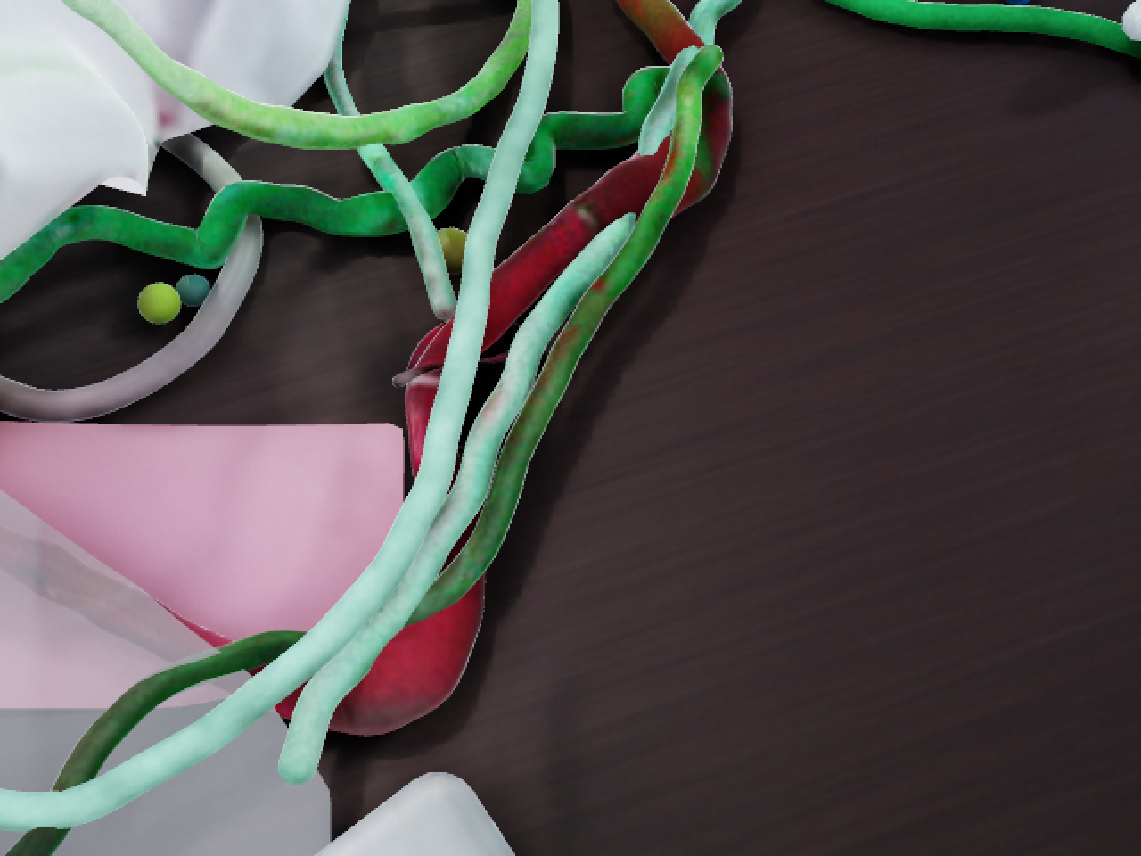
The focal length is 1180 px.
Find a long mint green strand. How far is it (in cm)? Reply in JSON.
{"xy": [118, 785], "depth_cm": 20.7}
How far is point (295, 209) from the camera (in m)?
0.278
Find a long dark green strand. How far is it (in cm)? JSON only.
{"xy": [555, 380], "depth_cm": 24.1}
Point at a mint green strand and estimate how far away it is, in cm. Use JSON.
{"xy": [359, 658], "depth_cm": 21.7}
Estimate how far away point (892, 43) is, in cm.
30.1
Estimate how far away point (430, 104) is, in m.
0.273
